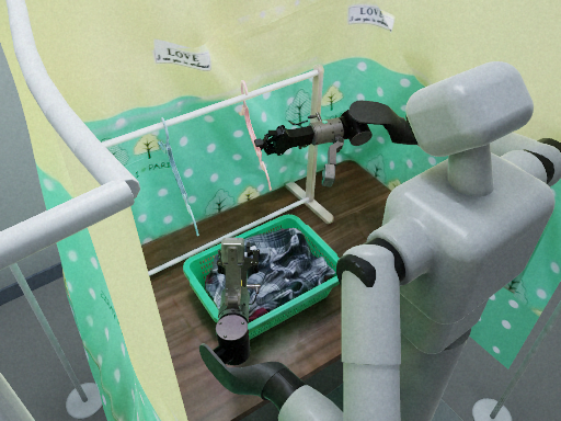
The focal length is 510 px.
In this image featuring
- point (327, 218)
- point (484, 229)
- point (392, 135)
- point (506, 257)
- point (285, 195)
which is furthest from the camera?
point (285, 195)

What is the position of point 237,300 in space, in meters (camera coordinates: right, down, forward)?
(-0.081, 0.169, 0.945)

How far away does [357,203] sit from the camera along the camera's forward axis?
1.614m

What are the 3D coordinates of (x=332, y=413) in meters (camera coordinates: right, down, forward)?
(0.080, 0.312, 0.777)

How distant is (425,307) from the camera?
0.886 metres

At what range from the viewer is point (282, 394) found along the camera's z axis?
0.825m

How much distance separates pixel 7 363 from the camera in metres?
2.013

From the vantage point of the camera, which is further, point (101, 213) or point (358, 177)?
point (358, 177)

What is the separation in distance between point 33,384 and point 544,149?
1.923 metres

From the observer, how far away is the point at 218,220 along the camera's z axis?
61.09 inches

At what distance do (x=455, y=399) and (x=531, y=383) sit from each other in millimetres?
322

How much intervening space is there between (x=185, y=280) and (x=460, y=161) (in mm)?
833

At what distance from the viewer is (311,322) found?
128.0 centimetres

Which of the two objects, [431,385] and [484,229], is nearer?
[484,229]

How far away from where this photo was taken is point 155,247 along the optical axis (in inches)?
57.86

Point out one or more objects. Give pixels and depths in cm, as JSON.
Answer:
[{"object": "blue folding hanger", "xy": [176, 175], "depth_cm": 115.8}, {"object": "pink folding hanger", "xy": [250, 128], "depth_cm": 124.6}, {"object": "clothing rack", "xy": [299, 193], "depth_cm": 162.4}]

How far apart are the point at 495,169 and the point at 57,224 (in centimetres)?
77.7

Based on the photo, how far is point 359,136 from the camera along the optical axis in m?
1.252
